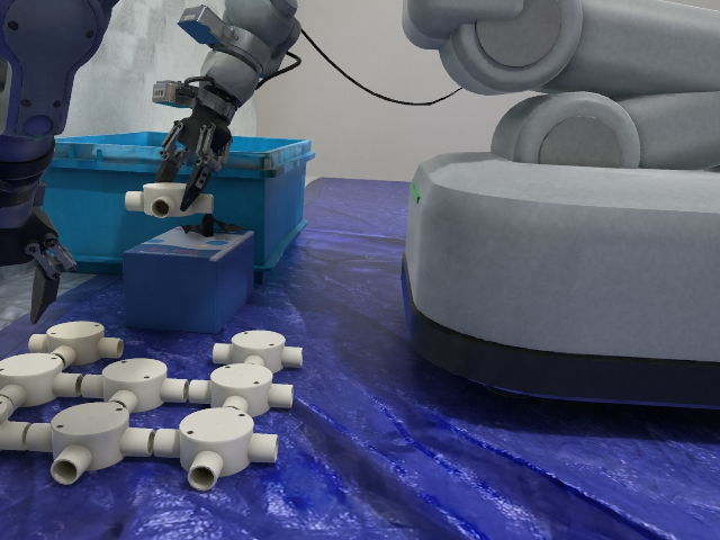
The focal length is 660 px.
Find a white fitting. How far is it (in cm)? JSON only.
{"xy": [147, 201], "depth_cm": 83.7}
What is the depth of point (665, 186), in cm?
66.2
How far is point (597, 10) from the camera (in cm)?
76.7
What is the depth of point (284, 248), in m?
1.352
